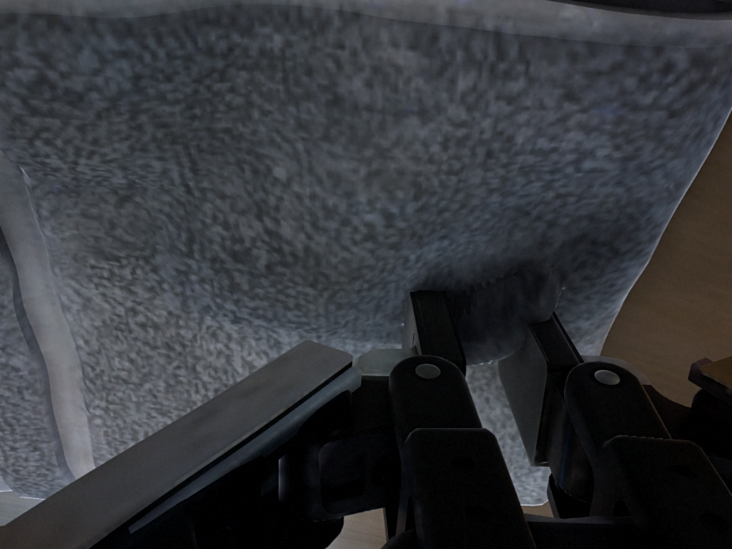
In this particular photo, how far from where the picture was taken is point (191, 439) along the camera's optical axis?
0.096 metres

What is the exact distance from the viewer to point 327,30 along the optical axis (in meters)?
0.114

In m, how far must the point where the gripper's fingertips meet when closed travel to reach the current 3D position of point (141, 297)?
0.073

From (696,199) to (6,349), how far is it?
159 mm

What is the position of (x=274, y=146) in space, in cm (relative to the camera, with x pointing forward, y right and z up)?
(13.1, -1.6, 2.2)

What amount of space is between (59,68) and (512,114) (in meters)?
0.069

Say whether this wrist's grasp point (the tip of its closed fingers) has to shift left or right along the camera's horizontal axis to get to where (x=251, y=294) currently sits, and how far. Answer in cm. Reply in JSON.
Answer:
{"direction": "left", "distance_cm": 4.7}

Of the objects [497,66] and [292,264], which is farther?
[292,264]

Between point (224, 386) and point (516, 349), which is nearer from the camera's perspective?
point (516, 349)

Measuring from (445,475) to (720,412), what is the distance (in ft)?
0.166

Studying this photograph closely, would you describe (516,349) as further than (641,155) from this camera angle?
Yes

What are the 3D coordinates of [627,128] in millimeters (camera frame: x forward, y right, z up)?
(121, 42, 23)

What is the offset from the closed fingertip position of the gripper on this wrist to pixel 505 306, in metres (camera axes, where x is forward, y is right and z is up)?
(-0.021, 0.004, 0.005)

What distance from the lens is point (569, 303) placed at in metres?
0.158

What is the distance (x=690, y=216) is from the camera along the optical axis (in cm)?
16.9

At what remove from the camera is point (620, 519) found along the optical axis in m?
0.097

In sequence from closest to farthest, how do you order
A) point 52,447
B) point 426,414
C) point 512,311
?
point 426,414, point 512,311, point 52,447

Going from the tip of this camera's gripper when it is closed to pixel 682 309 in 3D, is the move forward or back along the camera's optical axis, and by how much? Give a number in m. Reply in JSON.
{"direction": "forward", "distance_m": 0.025}

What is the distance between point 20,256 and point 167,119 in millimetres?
58

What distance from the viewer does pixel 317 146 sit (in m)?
0.129

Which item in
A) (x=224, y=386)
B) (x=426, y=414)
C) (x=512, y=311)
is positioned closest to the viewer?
(x=426, y=414)

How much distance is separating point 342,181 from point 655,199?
5.6 cm

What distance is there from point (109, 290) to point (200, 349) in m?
0.024

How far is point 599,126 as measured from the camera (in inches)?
4.75

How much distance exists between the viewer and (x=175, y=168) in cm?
13.8

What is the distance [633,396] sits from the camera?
0.119m

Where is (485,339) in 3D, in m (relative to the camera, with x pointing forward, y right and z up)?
(0.149, 0.023, -0.013)
